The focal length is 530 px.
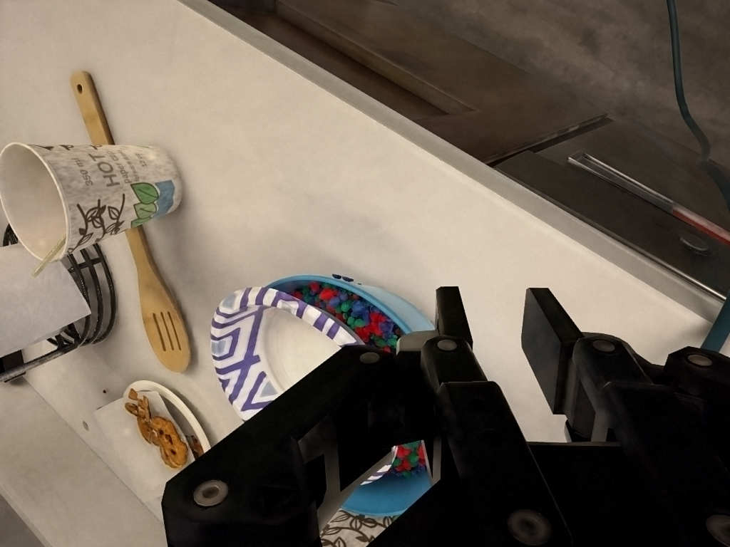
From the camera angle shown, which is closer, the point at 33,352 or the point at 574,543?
the point at 574,543

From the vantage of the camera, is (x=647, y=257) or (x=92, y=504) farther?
(x=92, y=504)

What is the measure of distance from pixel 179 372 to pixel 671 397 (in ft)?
1.732

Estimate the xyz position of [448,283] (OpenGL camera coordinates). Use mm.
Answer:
(56, -7, -355)

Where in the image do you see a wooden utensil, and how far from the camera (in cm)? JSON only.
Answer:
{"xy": [175, 346], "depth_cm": 53.0}

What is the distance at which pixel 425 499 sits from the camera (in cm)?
8.4

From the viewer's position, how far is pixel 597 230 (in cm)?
33.6

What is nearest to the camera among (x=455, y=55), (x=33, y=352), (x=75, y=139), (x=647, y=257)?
(x=647, y=257)

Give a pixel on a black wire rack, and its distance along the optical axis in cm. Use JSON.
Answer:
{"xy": [89, 262], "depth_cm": 54.7}

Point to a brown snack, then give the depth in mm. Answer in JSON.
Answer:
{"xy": [175, 446], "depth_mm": 567}

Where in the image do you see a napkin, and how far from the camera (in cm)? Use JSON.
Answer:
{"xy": [150, 478], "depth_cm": 59.7}

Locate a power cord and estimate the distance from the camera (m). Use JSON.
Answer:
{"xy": [719, 180], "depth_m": 0.382}

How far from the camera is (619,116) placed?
103.2cm

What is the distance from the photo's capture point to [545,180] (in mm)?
369

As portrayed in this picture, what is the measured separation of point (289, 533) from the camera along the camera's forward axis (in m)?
0.076

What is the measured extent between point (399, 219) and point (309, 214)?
77 mm

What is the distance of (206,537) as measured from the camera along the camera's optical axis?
0.251 ft

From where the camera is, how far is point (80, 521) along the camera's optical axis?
2.100 ft

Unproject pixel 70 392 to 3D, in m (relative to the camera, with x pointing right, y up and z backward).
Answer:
(-0.388, -0.158, -0.697)

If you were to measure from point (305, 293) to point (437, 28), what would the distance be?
85.6 centimetres

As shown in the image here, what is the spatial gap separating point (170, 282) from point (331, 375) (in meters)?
0.442

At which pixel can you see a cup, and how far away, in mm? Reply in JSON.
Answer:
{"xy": [131, 181], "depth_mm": 415}

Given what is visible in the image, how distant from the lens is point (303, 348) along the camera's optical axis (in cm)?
37.2
